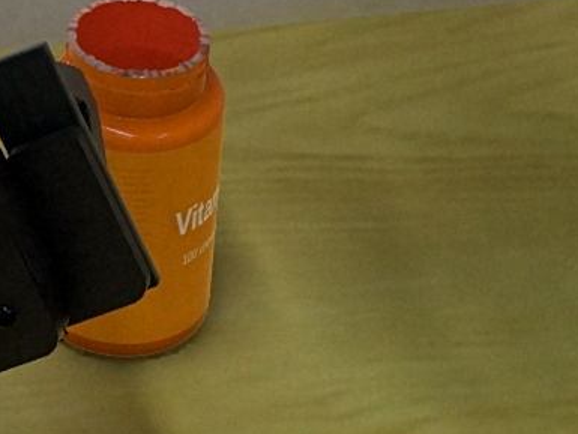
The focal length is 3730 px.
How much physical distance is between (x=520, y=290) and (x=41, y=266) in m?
0.255

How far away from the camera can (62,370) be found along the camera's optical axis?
1.077 meters

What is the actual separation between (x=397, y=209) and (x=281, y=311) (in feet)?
0.214

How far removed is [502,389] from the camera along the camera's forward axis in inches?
42.75

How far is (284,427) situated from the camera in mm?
1064

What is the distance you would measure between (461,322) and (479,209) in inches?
2.26

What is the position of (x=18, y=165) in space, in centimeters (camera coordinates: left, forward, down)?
(6.6, 90.9, -1.2)

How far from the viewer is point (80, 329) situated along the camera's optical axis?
3.533 ft

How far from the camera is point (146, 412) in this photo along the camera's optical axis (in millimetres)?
1065

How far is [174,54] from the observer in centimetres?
106.5

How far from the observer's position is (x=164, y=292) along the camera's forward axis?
42.09 inches

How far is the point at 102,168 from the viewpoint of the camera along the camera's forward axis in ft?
2.995

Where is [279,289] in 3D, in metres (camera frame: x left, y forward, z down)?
(0.003, 1.116, 0.022)

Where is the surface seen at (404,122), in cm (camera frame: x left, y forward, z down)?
(-3.7, 119.0, -3.0)

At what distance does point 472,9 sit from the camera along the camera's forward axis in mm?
1246

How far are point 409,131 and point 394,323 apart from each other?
0.326 ft
